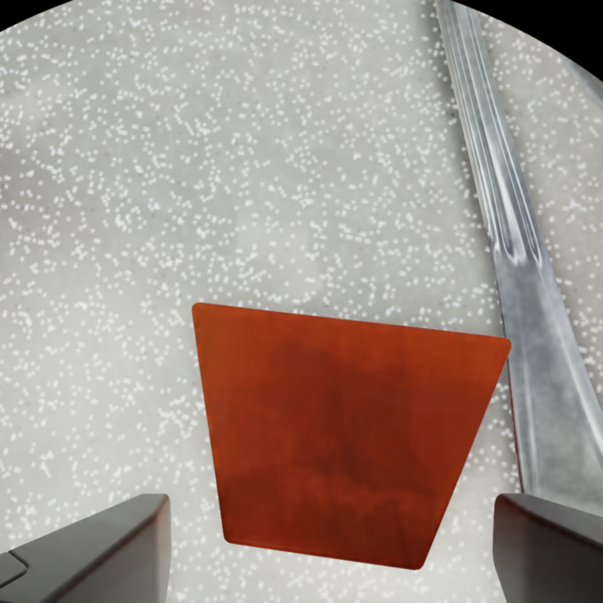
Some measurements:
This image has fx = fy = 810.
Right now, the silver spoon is 4.8 centimetres from the gripper tips.
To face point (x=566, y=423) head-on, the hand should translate 4.2 centimetres right and 1.0 centimetres up.
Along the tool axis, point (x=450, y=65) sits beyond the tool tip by 4.3 centimetres.
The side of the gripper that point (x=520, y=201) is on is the right.
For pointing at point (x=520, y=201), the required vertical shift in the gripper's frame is up.
